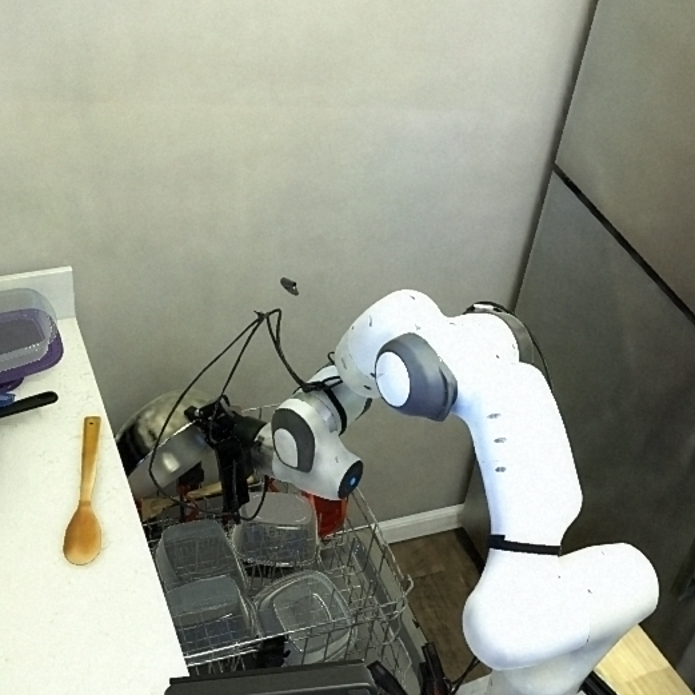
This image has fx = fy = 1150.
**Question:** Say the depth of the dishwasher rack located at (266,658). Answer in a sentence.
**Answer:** The distance between the lens and the dishwasher rack located at (266,658) is 6.2 feet.

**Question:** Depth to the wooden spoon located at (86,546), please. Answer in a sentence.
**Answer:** In this image, the depth of the wooden spoon located at (86,546) is roughly 5.5 feet.

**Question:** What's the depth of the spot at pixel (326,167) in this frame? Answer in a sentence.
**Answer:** In this image, the depth of the spot at pixel (326,167) is roughly 6.8 feet.

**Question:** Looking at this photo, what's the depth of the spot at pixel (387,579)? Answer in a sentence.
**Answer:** The range from the camera to the spot at pixel (387,579) is 8.5 feet.

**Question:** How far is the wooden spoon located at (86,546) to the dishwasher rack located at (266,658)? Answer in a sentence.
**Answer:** The Euclidean distance from the wooden spoon located at (86,546) to the dishwasher rack located at (266,658) measures 1.3 feet.

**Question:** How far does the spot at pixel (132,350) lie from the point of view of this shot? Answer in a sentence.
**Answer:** From the viewpoint of this photo, the spot at pixel (132,350) is 7.2 feet away.

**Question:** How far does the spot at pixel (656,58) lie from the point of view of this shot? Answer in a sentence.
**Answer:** In camera coordinates, the spot at pixel (656,58) has a depth of 6.2 feet.

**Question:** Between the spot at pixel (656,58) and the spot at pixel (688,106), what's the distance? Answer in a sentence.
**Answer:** Going straight from the spot at pixel (656,58) to the spot at pixel (688,106) covers 0.4 feet.

